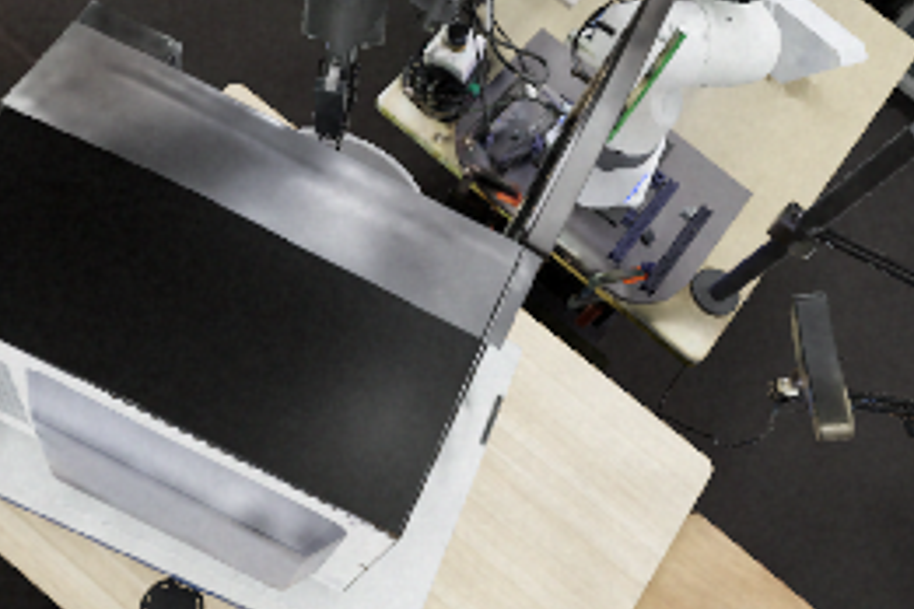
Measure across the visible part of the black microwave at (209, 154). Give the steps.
Physical size: about 43.7 cm
Edges: (42, 59), (510, 326)
Size in pixels = sqrt((510 - 42)^2 + (326 - 59)^2) = 539 px
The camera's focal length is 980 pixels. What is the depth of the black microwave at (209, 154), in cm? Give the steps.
Distance = focal length * physical size / size in pixels = 980 * 43.7 / 539 = 79.5 cm
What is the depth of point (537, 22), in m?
1.75
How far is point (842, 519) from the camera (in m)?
2.35
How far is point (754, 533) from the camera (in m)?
2.28
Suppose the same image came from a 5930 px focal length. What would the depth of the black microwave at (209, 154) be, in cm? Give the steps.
Distance = focal length * physical size / size in pixels = 5930 * 43.7 / 539 = 480.8 cm
